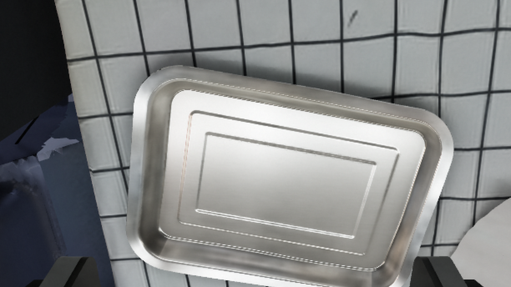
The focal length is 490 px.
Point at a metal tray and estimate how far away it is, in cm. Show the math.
Position in the image: (327, 186)
Endpoints: (130, 160), (433, 212)
Span in the image = √((433 − 130)² + (212 − 160)²) = 307 px
Real span ≈ 25.5 cm
Depth = focal length × real span ÷ span in the image = 490 × 25.5 ÷ 307 = 40.7 cm
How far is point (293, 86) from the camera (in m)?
0.37
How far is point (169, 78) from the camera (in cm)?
36.7
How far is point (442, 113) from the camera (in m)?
0.39
